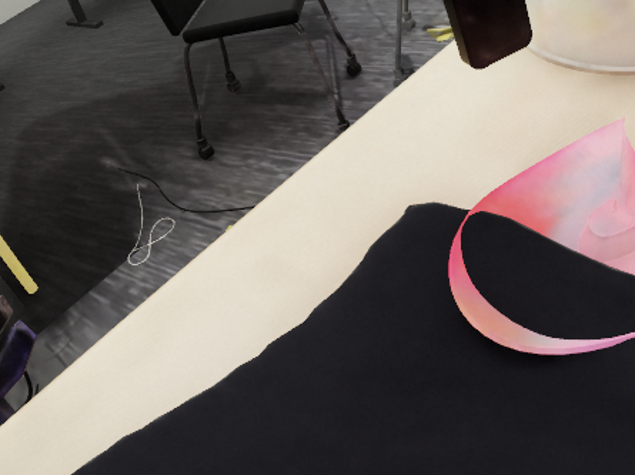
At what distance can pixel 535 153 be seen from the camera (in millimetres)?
194

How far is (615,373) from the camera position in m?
0.106

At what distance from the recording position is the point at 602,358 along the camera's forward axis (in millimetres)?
109

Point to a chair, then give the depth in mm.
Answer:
(240, 10), 1875 mm

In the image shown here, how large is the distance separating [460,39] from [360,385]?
0.305ft

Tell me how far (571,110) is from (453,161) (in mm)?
53

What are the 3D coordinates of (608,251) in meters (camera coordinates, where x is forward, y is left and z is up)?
(0.135, -0.072, -0.004)

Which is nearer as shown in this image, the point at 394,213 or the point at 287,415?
the point at 287,415

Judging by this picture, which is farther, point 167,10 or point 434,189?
point 167,10

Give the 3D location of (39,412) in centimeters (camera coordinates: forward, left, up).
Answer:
(16.5, 8.5, -5.5)

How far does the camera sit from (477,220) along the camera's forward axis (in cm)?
14.7

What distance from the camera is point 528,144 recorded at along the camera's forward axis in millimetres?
198

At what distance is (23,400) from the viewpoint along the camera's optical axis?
1500mm

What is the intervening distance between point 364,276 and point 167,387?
6.4cm

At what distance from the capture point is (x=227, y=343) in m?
0.169

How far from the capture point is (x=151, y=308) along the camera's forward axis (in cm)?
18.8

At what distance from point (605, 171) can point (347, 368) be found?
94 mm

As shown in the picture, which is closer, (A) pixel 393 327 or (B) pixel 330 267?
(A) pixel 393 327
